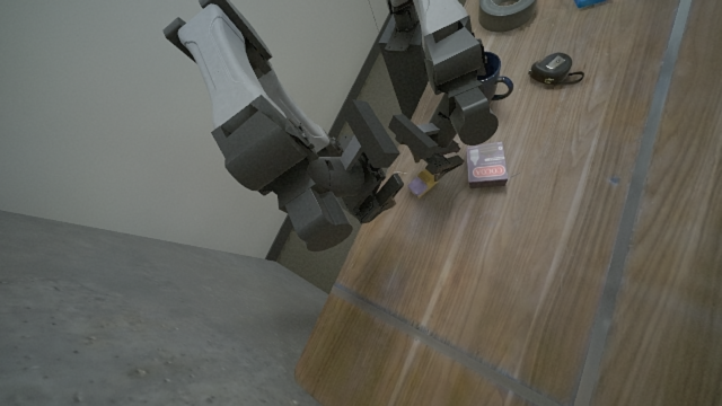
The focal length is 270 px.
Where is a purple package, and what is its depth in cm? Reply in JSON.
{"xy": [485, 175], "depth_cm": 56.1}
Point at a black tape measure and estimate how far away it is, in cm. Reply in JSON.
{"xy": [552, 71], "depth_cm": 58.1}
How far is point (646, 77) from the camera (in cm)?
54.7
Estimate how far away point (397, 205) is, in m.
0.644
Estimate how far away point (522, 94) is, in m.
0.626
